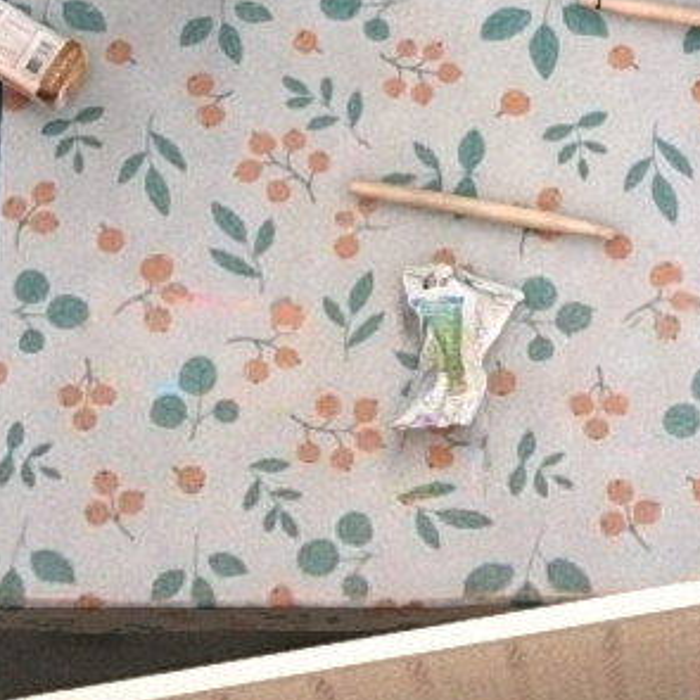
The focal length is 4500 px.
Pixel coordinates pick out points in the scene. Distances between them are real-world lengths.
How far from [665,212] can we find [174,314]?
0.436m

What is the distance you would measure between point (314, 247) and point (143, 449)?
23.0cm

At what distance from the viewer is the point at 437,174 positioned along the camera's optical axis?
12.874ft

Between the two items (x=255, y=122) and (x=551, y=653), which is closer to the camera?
(x=551, y=653)

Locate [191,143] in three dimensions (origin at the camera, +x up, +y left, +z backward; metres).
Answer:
(0.181, 0.139, -3.944)

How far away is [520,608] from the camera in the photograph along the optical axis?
3.873m

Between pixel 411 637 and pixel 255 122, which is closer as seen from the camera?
pixel 411 637

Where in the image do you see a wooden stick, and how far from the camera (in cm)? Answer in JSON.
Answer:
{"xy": [651, 8], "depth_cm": 392.4}

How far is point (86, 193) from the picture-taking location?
155.16 inches

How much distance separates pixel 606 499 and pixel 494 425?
11.6 cm

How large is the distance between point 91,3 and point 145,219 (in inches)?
7.94

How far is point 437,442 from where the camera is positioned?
152.79 inches

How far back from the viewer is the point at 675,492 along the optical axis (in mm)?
3859

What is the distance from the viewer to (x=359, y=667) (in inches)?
114.86

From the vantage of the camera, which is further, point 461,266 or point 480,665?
point 461,266

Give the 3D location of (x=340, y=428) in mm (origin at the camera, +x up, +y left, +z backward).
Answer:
(-68, 8, -3888)

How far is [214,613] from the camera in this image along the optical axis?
3890 mm

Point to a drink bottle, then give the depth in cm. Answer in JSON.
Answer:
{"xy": [29, 53], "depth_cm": 390.9}

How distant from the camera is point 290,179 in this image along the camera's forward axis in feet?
12.900
